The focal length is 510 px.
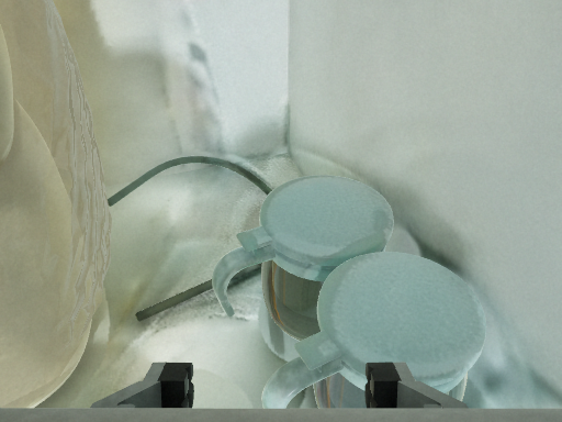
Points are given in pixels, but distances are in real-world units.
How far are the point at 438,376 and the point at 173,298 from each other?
215mm

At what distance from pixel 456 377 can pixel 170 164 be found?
333 millimetres

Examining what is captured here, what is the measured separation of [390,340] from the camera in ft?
0.809

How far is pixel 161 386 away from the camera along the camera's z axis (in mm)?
175

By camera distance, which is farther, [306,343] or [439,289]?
[439,289]

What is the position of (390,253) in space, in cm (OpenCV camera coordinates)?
(6.3, 2.5, 29.6)

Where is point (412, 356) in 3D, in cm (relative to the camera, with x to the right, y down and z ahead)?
(6.2, 6.8, 23.9)

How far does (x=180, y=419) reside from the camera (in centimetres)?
13.5

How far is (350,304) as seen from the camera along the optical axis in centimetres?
26.4

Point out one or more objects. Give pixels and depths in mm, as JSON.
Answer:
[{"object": "dark cord", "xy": [124, 193], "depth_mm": 447}]

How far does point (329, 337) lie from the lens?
0.821ft

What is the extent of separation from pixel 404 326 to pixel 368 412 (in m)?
0.119

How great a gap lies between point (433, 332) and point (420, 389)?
3.42 inches

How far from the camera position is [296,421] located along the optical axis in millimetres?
134

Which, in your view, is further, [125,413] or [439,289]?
[439,289]

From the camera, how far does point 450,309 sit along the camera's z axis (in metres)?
0.262

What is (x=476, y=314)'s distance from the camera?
0.851ft

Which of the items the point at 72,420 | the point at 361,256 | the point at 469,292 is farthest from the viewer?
the point at 361,256
